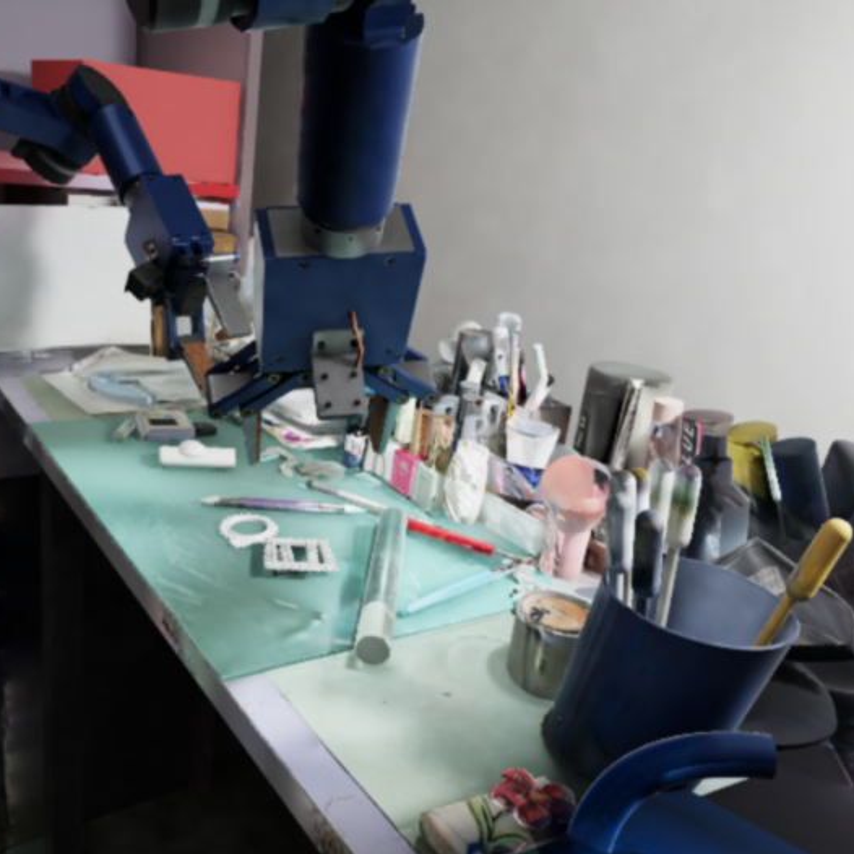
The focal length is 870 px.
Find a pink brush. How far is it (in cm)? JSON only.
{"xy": [573, 517], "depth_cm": 60.0}
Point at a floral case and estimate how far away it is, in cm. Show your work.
Location: (544, 815)
Opposite edges: (428, 841), (571, 791)
Size in pixels = √((571 − 428)² + (841 − 791)²) = 151 px
Actual size ≈ 7.1 cm
Depth = focal length × actual size / size in pixels = 870 × 7.1 / 151 = 40.9 cm
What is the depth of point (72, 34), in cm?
122.7
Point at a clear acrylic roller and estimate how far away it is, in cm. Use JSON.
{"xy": [372, 616], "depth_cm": 51.8}
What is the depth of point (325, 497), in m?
0.73
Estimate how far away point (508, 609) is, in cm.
59.0
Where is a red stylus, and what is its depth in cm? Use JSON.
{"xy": [455, 536], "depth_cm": 65.6}
